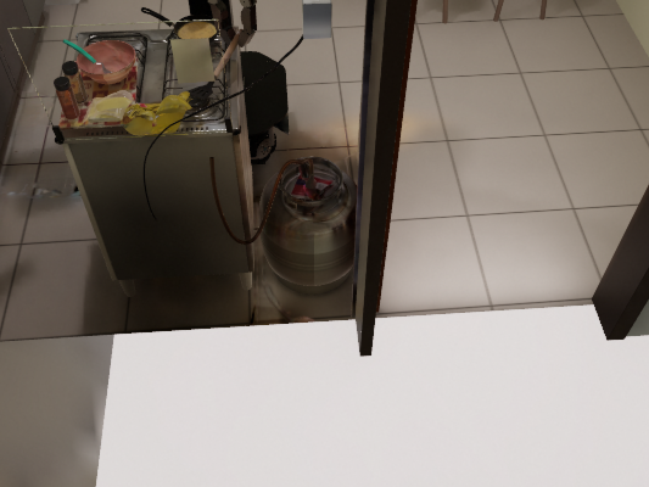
The glass stove lid at pixel (158,76) is at a depth of one hundred seventy-eight centimetres.
Of the pair point (228,223) and point (4,63), the one farther out is point (4,63).
Point (4,63) lies at a distance from the glass stove lid at pixel (158,76) of about one hundred forty-nine centimetres.
Between point (645,261) and point (253,106), the nearer to the camera turns out to be point (645,261).
The distance from the camera to point (339,241) is two hundred forty-one centimetres.
